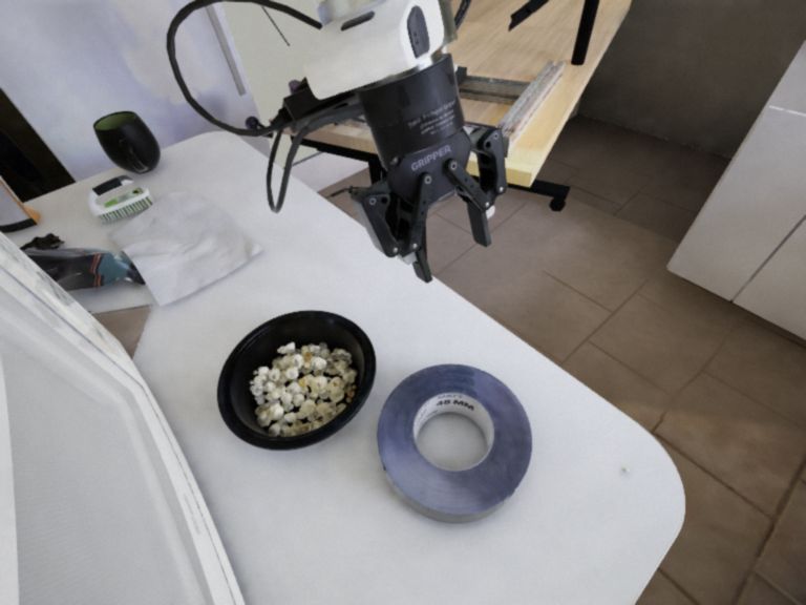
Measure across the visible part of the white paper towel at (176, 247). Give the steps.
True span ~ 18.3 cm
Edge pixels: (139, 273), (224, 215)
Apparent span = sqrt((224 - 139)**2 + (273 - 215)**2) = 103 px
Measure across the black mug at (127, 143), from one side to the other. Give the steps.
True span ~ 10.1 cm
Edge pixels: (106, 154), (150, 132)
Apparent span = sqrt((150 - 106)**2 + (154 - 132)**2) = 49 px
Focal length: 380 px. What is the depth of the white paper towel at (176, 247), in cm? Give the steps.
Depth = focal length * true span / apparent span = 380 * 18.3 / 103 = 67.5 cm
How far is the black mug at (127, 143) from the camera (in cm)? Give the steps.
Depth = focal length * true span / apparent span = 380 * 10.1 / 49 = 78.3 cm
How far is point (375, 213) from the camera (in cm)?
30.4
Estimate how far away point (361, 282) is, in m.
0.60
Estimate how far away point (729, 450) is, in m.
1.10
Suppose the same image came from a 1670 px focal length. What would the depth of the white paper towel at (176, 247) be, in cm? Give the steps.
Depth = focal length * true span / apparent span = 1670 * 18.3 / 103 = 296.7 cm
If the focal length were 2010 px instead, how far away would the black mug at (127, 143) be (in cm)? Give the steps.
Depth = focal length * true span / apparent span = 2010 * 10.1 / 49 = 414.3 cm
